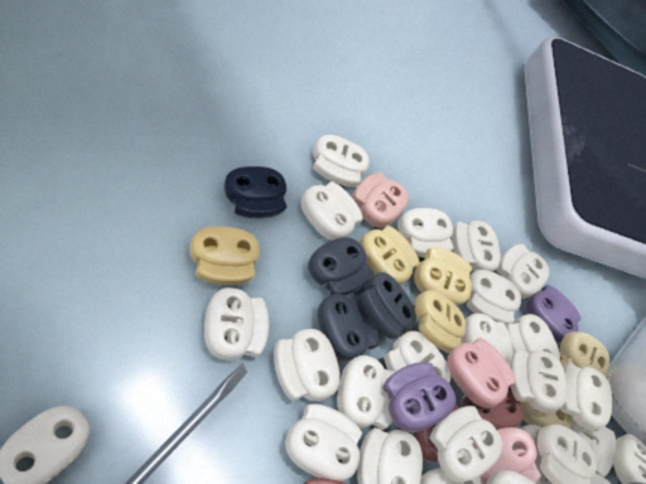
Prompt: closest to cam between the white cord lock at pixel (307, 353) and the purple cord lock at pixel (548, 299)?
Response: white cord lock

Prompt: Please tell me the depth of the dark cord lock at pixel (355, 267) as seen from the camera. Report lengths in inches. A rough figure will do. Leave out the unit.
Response: 7

Prompt: Distance of the spot at pixel (168, 306) from camera < 10in? (Y/N)
Response: Y.

